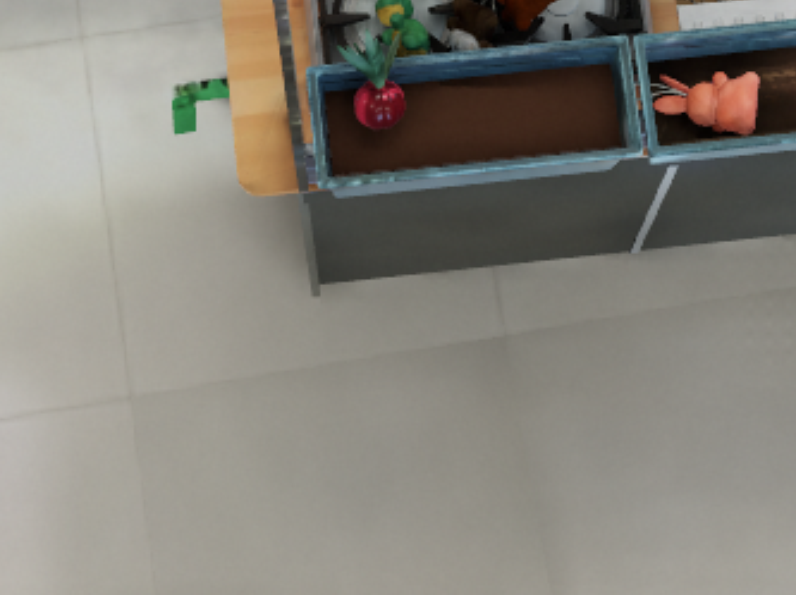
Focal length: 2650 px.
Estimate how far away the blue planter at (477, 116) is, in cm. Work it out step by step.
True size ≈ 26.1 cm
Edges: (313, 133), (635, 100)
Size in pixels = √((635 - 313)² + (133 - 100)²) = 324 px
Depth = focal length × true size / size in pixels = 2650 × 26.1 / 324 = 213.5 cm
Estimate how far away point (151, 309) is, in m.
2.812
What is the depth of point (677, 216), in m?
2.642
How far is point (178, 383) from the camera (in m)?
2.790
